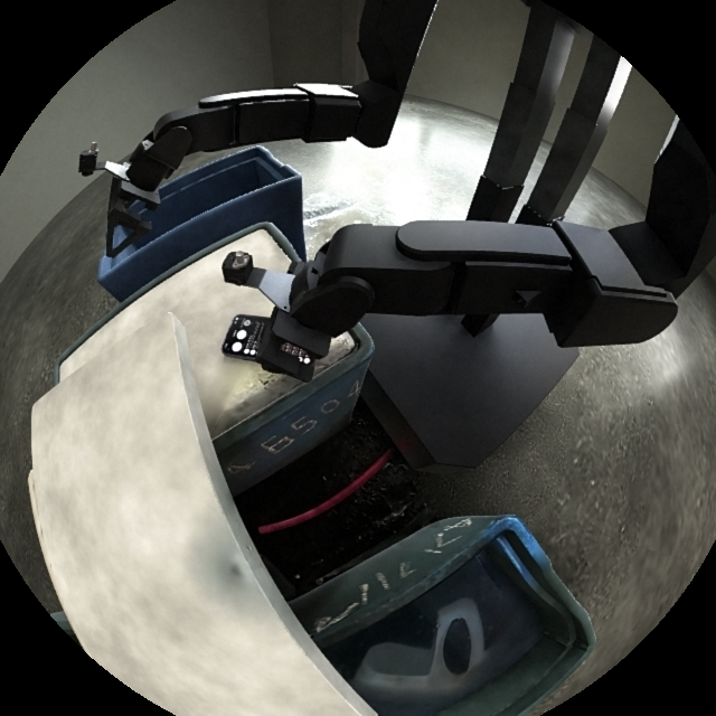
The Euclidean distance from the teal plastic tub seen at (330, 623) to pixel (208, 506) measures 22.9 cm.
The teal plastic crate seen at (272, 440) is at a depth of 37.8 cm.
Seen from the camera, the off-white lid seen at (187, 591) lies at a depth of 15.6 cm.
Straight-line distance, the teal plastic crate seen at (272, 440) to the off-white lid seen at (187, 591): 24.5 cm.
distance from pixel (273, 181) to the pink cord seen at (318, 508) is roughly 97.3 cm
